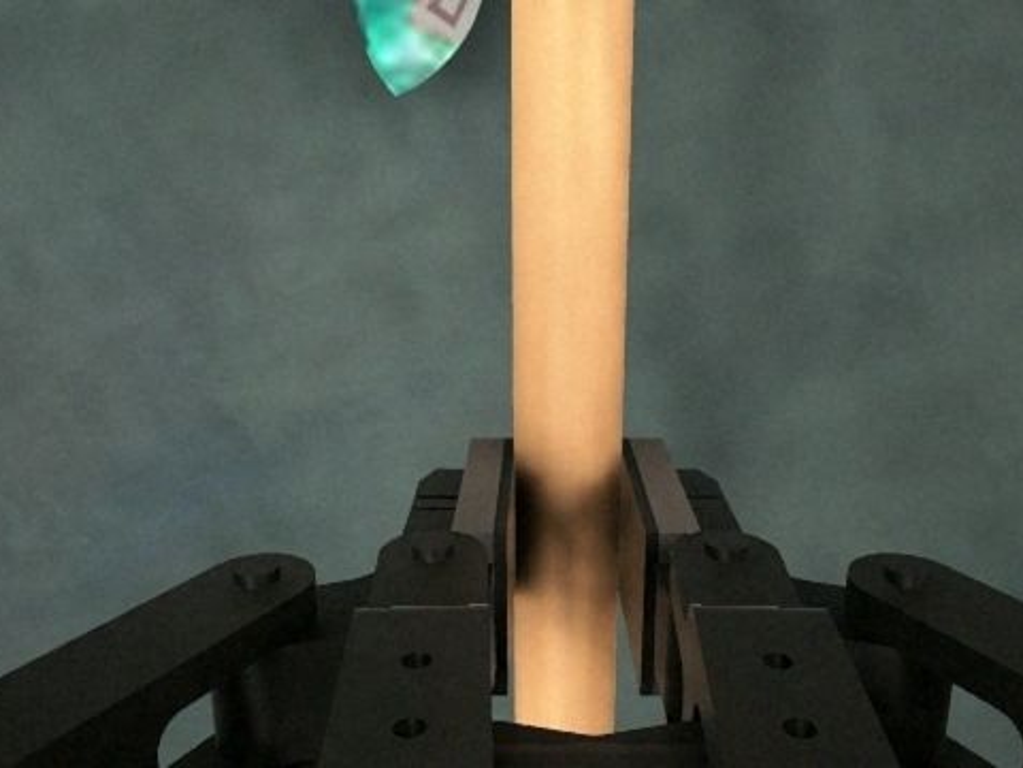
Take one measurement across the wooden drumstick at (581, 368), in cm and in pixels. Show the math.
True size: about 1.5 cm
Edge pixels: (513, 368), (623, 368)
Size in pixels = 623 - 513 = 110 px
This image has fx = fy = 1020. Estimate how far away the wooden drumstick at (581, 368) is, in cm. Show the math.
Depth = focal length * true size / size in pixels = 1020 * 1.5 / 110 = 13.9 cm
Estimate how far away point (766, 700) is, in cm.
7.7
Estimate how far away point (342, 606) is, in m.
0.11
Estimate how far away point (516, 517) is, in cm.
14.8
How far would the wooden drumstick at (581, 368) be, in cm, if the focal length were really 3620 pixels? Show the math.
Depth = focal length * true size / size in pixels = 3620 * 1.5 / 110 = 49.4 cm
